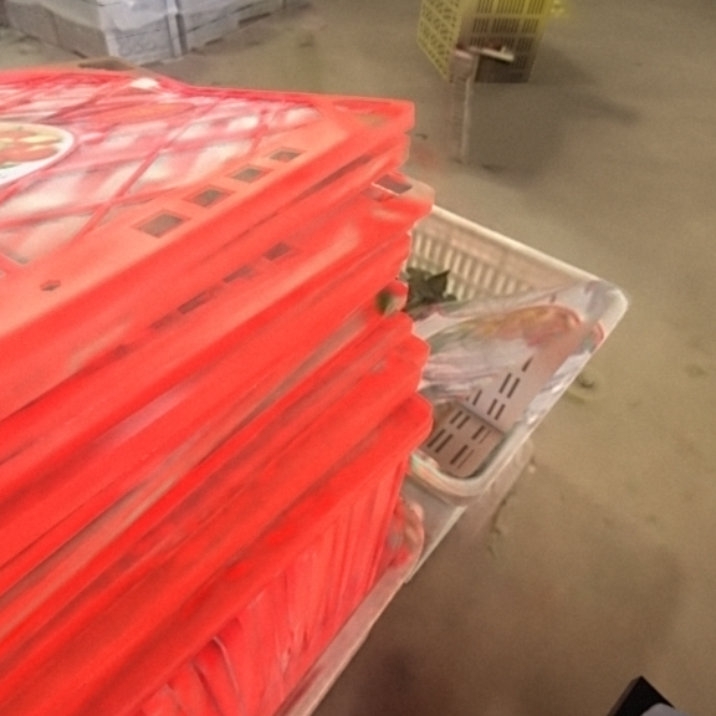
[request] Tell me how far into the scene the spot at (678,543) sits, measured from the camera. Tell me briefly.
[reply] The z-distance from the camera to the spot at (678,543) is 73.4 centimetres.
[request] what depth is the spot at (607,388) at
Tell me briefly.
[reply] The camera is separated from the spot at (607,388) by 90.6 centimetres.
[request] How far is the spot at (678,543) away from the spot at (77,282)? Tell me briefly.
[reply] From the spot at (678,543) to the spot at (77,282) it is 81.4 centimetres.
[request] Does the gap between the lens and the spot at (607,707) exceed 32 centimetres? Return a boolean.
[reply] True
